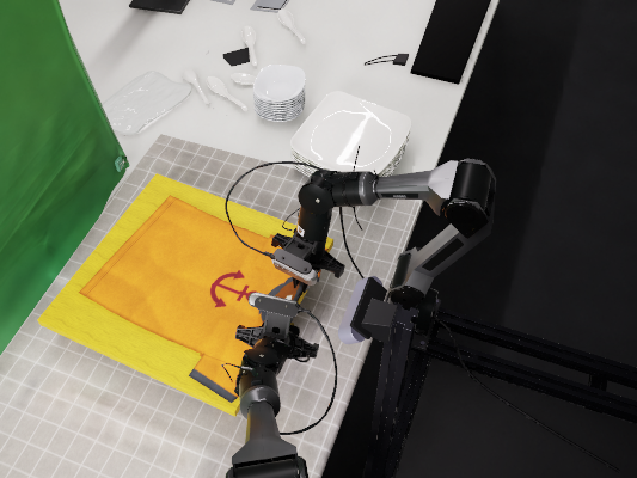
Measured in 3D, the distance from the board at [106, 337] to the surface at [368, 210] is 0.64 m.
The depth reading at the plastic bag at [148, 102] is 1.80 m.
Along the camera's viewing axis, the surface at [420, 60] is 1.90 m out.
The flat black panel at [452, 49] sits 1.92 m from the camera.
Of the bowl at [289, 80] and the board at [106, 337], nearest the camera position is the board.
